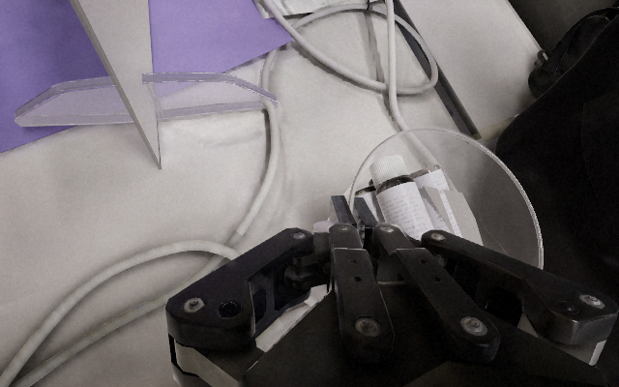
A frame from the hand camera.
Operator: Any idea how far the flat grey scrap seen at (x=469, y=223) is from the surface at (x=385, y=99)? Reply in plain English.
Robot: 17.8 cm
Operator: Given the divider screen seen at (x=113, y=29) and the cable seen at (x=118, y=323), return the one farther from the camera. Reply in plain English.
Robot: The farther one is the cable.
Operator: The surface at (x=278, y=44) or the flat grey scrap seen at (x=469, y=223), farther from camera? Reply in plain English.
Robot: The surface at (x=278, y=44).
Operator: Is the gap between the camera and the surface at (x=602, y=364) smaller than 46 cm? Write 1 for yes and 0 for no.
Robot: 1
